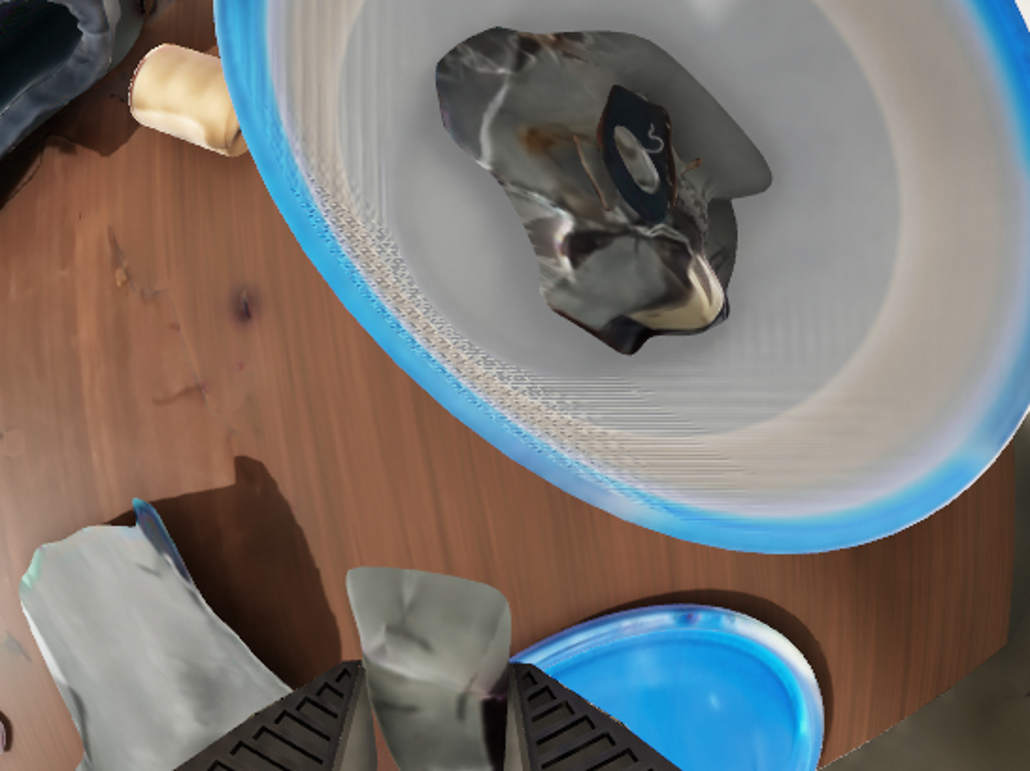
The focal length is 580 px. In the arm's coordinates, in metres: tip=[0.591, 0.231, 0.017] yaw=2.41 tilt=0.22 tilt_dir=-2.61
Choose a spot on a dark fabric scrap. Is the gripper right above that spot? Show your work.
Dark fabric scrap: pixel (617, 114)
Spot straight below the gripper: (428, 565)
Error right in the picture ≈ 0.061 m
Error up in the picture ≈ 0.150 m
Picture right, in the arm's axes = (cos(yaw), sin(yaw)) = (cos(2.41), sin(2.41)) = (-0.744, 0.668)
Picture up, in the arm's axes = (-sin(yaw), cos(yaw)) = (-0.668, -0.744)
Move = error right · picture right + error up · picture up = 0.061 · (-0.744, 0.668) + 0.150 · (-0.668, -0.744) = (-0.146, -0.071) m
New position = tip + move = (0.591, 0.231) + (-0.146, -0.071) = (0.445, 0.160) m
Distance to move = √((-0.146)² + (-0.071)²) = 0.162 m
Lined up (within 0.02 m)? 0.162 ≥ 0.02, so no
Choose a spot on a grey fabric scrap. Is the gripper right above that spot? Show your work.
Grey fabric scrap: pixel (604, 193)
Spot straight below the gripper: (428, 565)
Error right in the picture ≈ 0.056 m
Error up in the picture ≈ 0.123 m
Picture right, in the arm's axes = (cos(yaw), sin(yaw)) = (cos(2.41), sin(2.41)) = (-0.744, 0.668)
Picture up, in the arm's axes = (-sin(yaw), cos(yaw)) = (-0.668, -0.744)
Move = error right · picture right + error up · picture up = 0.056 · (-0.744, 0.668) + 0.123 · (-0.668, -0.744) = (-0.124, -0.054) m
New position = tip + move = (0.591, 0.231) + (-0.124, -0.054) = (0.467, 0.177) m
Distance to move = √((-0.124)² + (-0.054)²) = 0.135 m
Lined up (within 0.02 m)? 0.135 ≥ 0.02, so no
